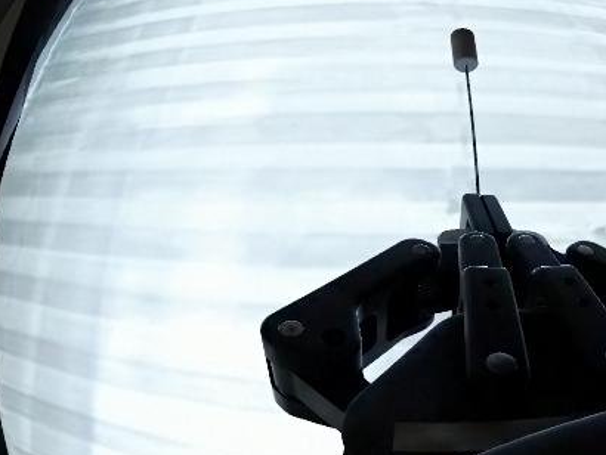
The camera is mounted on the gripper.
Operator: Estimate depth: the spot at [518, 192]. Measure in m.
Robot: Depth: 0.195 meters.
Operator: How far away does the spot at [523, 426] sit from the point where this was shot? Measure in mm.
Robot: 59 millimeters, roughly.
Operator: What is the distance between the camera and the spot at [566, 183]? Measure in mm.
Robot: The spot at [566, 183] sits about 191 millimeters away.
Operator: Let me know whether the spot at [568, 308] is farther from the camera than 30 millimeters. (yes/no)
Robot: yes
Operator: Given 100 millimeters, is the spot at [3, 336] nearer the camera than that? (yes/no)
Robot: no
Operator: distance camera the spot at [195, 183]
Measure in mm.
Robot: 232 millimeters, roughly.
